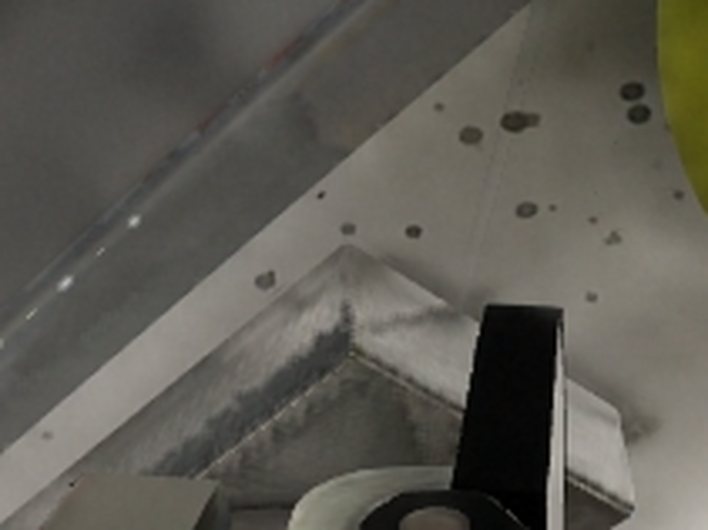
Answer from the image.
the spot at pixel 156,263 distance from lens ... 0.227 m
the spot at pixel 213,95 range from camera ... 0.215 m
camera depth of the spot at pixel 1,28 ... 0.268 m
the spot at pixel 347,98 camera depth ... 0.210 m
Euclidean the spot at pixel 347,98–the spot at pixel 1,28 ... 0.076 m
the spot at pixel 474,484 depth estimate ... 0.130 m
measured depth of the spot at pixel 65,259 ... 0.227 m
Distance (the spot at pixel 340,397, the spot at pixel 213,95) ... 0.038 m
